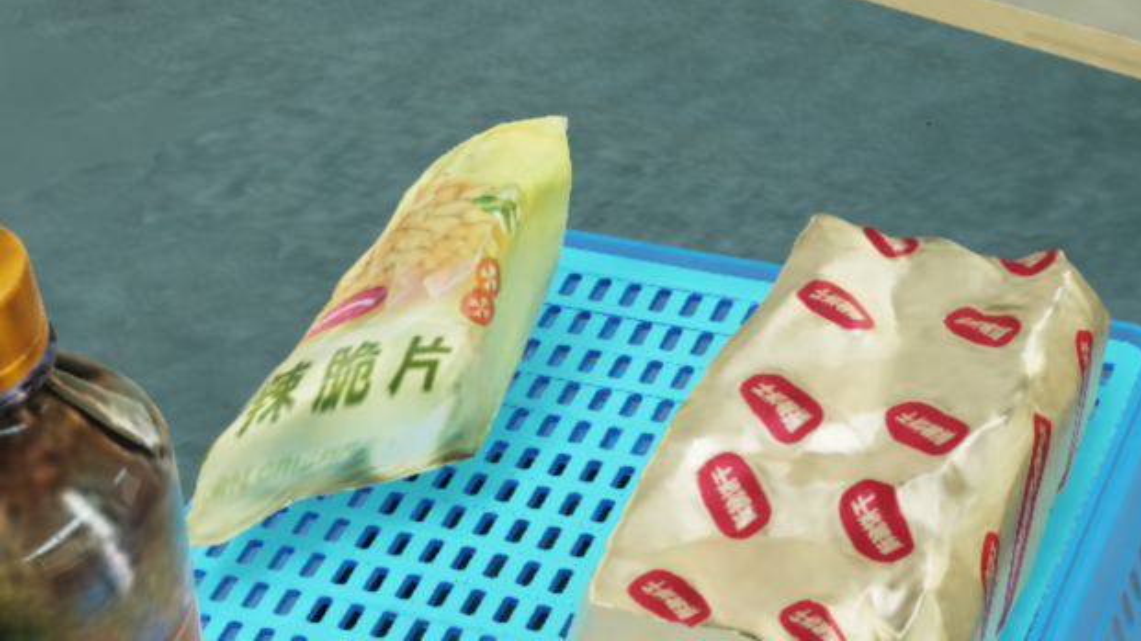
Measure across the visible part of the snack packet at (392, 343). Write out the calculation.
Physical span: about 4.3 cm
Endpoints: (332, 297), (492, 420)
Span in pixels = sqrt((492 - 332)^2 + (420 - 297)^2) = 202 px
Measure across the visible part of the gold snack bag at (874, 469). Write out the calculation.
Physical span: about 7.7 cm
Endpoints: (689, 396), (1041, 536)
Span in pixels = sqrt((1041 - 689)^2 + (536 - 396)^2) = 379 px
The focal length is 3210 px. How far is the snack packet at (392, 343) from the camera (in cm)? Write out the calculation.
Distance = focal length * physical span / span in pixels = 3210 * 4.3 / 202 = 68.3 cm
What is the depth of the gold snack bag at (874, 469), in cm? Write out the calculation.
Distance = focal length * physical span / span in pixels = 3210 * 7.7 / 379 = 65.2 cm
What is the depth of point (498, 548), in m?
0.680
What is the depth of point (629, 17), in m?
1.023
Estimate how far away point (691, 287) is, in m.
0.746
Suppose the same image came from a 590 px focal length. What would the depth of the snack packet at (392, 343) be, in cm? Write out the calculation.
Distance = focal length * physical span / span in pixels = 590 * 4.3 / 202 = 12.6 cm
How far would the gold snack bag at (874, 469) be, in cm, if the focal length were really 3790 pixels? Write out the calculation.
Distance = focal length * physical span / span in pixels = 3790 * 7.7 / 379 = 77.0 cm
